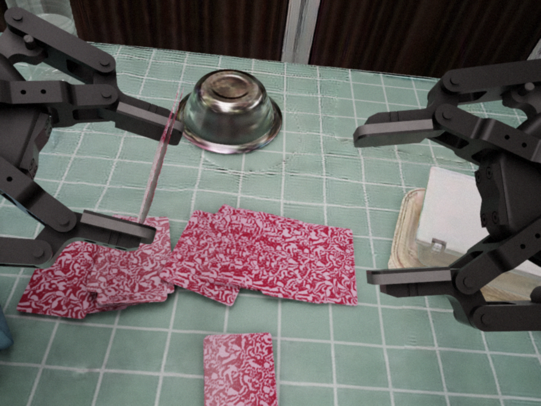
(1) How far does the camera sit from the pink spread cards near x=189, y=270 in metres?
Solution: 0.407 m
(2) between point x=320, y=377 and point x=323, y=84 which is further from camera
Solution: point x=323, y=84
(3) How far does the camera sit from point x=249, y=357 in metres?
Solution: 0.367 m
